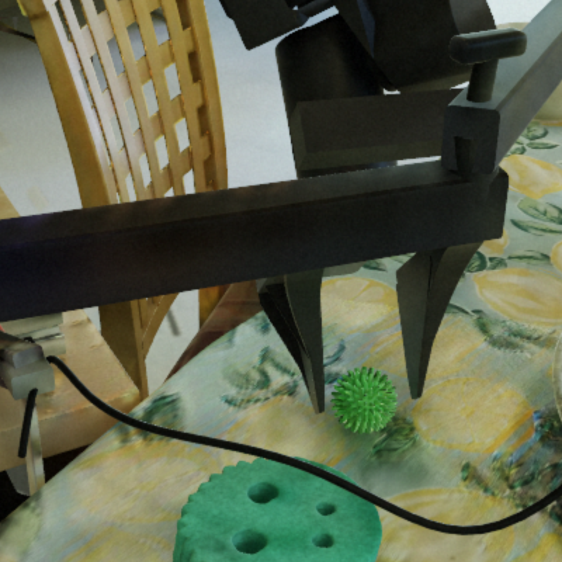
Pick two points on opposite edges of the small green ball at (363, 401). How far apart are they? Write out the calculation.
True size ≈ 3.8 cm
Opposite edges: (358, 434), (369, 369)
Apparent size = √((369 − 358)² + (434 − 369)²) = 66 px
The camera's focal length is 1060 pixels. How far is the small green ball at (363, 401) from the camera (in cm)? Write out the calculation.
Distance = focal length × true size / apparent size = 1060 × 3.8 / 66 = 61.0 cm
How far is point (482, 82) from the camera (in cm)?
36.9
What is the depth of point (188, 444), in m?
0.604
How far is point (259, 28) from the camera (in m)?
0.561
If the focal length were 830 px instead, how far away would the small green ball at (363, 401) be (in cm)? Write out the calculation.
Distance = focal length × true size / apparent size = 830 × 3.8 / 66 = 47.8 cm
